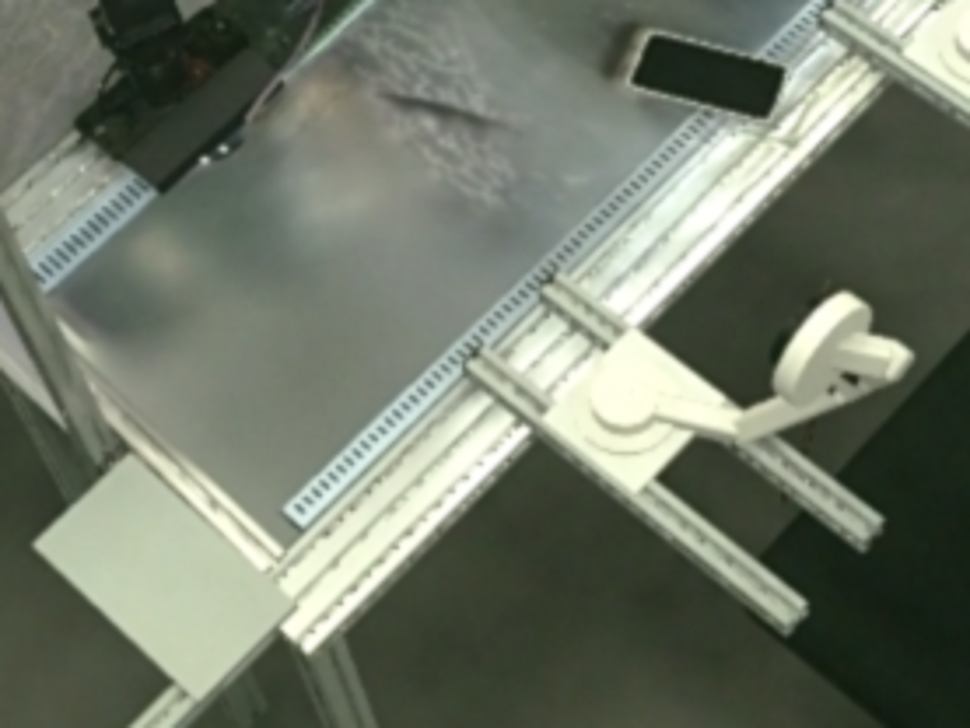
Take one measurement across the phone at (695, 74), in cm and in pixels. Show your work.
Physical span ≈ 15.6 cm
Endpoints: (637, 59), (782, 97)
Span in pixels = √((782 - 637)² + (97 - 59)²) = 150 px
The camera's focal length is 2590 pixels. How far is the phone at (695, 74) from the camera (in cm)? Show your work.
Depth = focal length · physical span / span in pixels = 2590 · 15.6 / 150 = 269.4 cm
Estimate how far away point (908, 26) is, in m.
2.682
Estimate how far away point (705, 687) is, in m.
3.105
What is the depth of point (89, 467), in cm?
302.7
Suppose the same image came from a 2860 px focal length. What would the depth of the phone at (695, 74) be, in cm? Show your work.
Depth = focal length · physical span / span in pixels = 2860 · 15.6 / 150 = 297.4 cm
